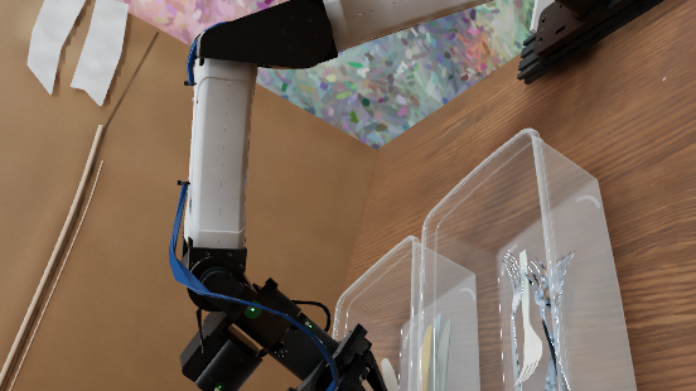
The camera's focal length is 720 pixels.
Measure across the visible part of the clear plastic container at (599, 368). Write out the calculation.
Real size ~ 19.7 cm
Edges: (418, 329), (620, 295)
Apparent size = sqrt((620 - 418)**2 + (329 - 295)**2) = 205 px
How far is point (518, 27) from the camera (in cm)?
157.5
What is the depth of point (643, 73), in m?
0.733
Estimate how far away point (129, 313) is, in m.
1.028
